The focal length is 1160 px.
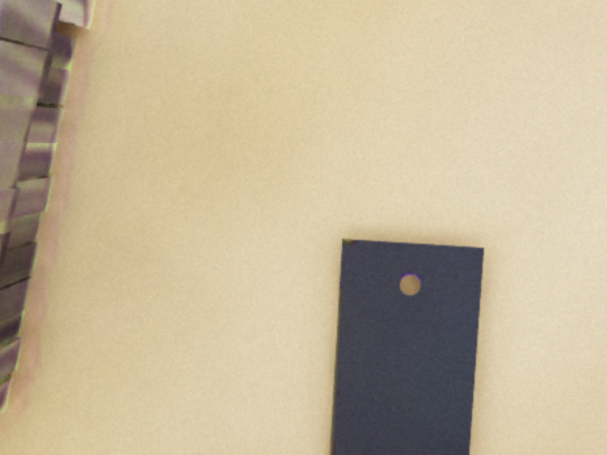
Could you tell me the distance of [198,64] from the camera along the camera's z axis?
25.6cm

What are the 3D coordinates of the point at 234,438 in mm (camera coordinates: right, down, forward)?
(-16, 48, 262)

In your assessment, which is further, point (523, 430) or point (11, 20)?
point (523, 430)

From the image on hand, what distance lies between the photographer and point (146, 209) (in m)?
0.26

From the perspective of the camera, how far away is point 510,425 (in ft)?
0.84

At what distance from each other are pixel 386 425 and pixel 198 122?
7.9 cm

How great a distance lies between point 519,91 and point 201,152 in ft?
0.23

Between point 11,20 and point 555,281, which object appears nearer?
point 11,20

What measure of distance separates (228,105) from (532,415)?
0.10 metres

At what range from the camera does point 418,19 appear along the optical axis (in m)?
0.25

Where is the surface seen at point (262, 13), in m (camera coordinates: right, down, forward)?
(-0.009, -0.047, 0.254)

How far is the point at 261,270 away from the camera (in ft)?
0.85

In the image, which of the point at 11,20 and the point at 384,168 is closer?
the point at 11,20

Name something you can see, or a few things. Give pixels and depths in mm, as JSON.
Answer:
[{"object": "dark tag", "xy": [429, 338], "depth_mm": 254}]

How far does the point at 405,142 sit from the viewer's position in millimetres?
254

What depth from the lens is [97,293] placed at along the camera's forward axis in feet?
0.86

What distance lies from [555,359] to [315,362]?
5.3 cm

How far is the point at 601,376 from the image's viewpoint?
0.26 metres
